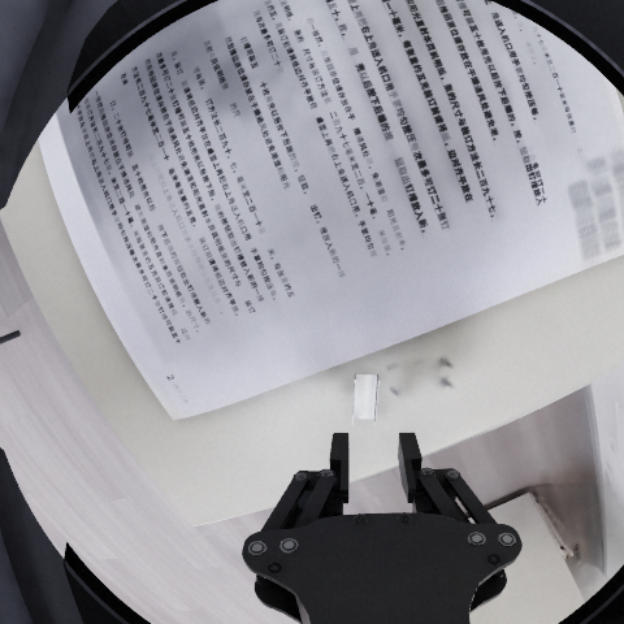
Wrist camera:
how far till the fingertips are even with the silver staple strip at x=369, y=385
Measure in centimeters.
About 3.5 cm, forward only.
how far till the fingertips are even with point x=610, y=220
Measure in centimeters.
About 3.6 cm, forward only.
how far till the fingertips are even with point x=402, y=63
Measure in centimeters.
About 3.5 cm, forward only.
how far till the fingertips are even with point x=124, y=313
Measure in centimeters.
About 2.8 cm, forward only.
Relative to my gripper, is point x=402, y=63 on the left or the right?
That's right.
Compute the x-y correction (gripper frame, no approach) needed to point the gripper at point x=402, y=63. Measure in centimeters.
You'd move 1.4 cm right and 17.2 cm up.
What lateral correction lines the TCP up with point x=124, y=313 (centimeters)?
For point x=124, y=313: 12.9 cm left.
